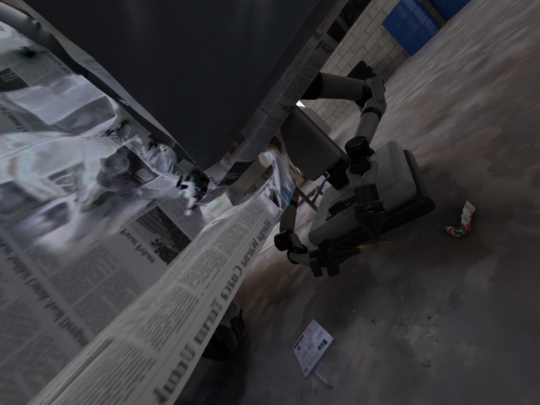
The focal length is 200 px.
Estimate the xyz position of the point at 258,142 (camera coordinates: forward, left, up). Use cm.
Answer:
(34.7, 2.0, 10.4)

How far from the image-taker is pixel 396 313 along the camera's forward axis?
0.54 metres

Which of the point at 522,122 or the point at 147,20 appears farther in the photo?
the point at 522,122

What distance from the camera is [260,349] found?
91.5 centimetres

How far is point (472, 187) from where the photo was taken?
0.64 m

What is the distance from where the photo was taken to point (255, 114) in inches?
15.61

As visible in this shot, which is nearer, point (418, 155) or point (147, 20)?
point (147, 20)

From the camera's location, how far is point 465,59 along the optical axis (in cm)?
151.4

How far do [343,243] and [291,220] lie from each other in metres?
0.27

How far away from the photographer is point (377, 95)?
654mm

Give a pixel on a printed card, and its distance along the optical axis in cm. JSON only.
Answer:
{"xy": [309, 350], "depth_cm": 68.4}

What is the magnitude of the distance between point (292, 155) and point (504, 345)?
77.8 cm

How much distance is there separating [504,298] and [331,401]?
0.45 metres

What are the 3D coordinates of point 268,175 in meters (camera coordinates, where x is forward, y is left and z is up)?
(0.570, 0.003, 0.077)

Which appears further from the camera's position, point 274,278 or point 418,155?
point 274,278

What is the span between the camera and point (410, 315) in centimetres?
50.9

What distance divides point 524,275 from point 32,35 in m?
1.21

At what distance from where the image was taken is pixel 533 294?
36.8cm
